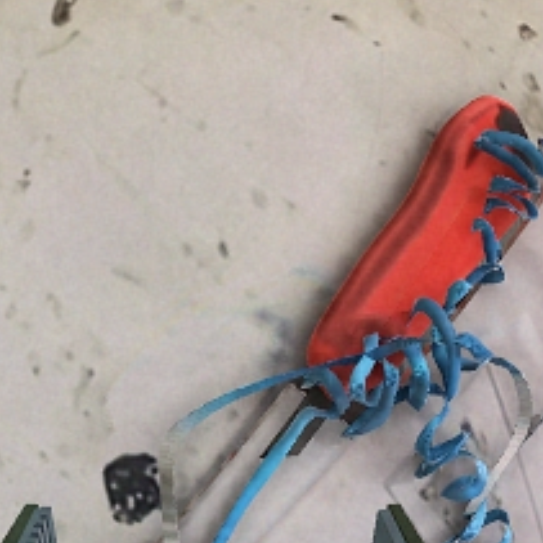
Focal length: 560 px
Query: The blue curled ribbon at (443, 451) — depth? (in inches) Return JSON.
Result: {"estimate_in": 8.5}
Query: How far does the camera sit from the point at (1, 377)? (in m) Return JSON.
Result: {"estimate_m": 0.201}
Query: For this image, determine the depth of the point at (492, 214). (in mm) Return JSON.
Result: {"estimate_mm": 226}
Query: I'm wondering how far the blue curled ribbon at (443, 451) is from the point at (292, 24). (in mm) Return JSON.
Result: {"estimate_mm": 201}
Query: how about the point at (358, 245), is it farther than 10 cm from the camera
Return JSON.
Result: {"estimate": true}
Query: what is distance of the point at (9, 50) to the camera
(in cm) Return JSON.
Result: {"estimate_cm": 22.1}
